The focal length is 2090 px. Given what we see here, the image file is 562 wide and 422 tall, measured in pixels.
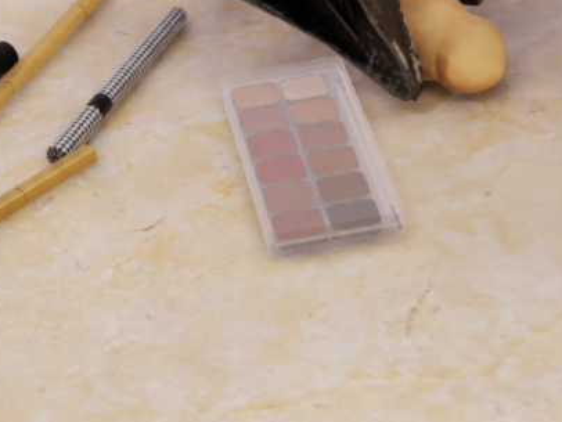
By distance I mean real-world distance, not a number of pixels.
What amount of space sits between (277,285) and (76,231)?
0.09 metres

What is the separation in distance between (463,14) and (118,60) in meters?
0.17

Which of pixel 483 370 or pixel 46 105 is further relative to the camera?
pixel 46 105

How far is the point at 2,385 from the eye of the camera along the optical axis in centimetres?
74.0

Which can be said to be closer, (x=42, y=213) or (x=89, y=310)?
(x=89, y=310)

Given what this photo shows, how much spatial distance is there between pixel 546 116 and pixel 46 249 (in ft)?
0.70

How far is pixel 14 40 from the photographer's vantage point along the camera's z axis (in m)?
0.97

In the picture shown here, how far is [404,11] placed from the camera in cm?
87.3

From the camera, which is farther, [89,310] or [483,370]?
[89,310]

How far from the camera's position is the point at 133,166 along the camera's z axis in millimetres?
859

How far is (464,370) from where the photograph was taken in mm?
720

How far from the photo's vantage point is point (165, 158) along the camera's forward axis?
0.86 metres

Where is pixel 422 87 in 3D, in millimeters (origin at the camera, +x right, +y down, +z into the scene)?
(59, -51, 866)

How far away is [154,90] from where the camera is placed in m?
0.91

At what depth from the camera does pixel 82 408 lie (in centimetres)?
72.3

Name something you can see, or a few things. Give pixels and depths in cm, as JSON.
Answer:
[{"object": "eyeshadow palette", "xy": [278, 137], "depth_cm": 84.0}]

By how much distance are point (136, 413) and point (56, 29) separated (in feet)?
0.94

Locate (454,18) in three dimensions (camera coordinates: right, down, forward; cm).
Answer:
(7.2, -8.0, 86.9)
